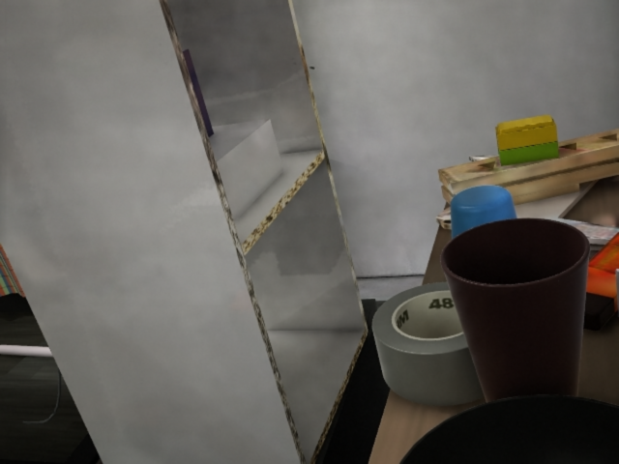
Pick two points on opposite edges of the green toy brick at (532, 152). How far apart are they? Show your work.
True size ≈ 6.5 cm
Endpoints: (499, 157), (557, 150)
Apparent size = √((557 − 499)² + (157 − 150)²) = 58 px
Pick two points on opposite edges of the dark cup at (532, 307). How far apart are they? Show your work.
True size ≈ 7.6 cm
Endpoints: (457, 313), (585, 304)
Apparent size = √((585 − 457)² + (313 − 304)²) = 128 px
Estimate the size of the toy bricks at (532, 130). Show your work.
True size ≈ 6.5 cm
Endpoints: (496, 137), (555, 127)
Apparent size = √((555 − 496)² + (137 − 127)²) = 60 px
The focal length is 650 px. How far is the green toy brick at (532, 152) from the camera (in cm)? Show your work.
Depth = focal length × true size / apparent size = 650 × 6.5 / 58 = 72.8 cm
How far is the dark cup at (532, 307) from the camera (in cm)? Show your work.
Depth = focal length × true size / apparent size = 650 × 7.6 / 128 = 38.6 cm
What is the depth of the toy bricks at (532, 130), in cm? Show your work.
Depth = focal length × true size / apparent size = 650 × 6.5 / 60 = 70.4 cm
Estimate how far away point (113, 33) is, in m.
0.578
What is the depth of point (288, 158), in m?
0.894
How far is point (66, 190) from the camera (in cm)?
67.7
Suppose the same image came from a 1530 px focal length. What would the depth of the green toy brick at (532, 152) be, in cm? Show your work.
Depth = focal length × true size / apparent size = 1530 × 6.5 / 58 = 171.5 cm
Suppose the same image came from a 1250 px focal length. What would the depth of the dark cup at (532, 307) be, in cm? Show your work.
Depth = focal length × true size / apparent size = 1250 × 7.6 / 128 = 74.2 cm
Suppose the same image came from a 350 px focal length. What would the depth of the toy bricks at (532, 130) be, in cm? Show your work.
Depth = focal length × true size / apparent size = 350 × 6.5 / 60 = 37.9 cm
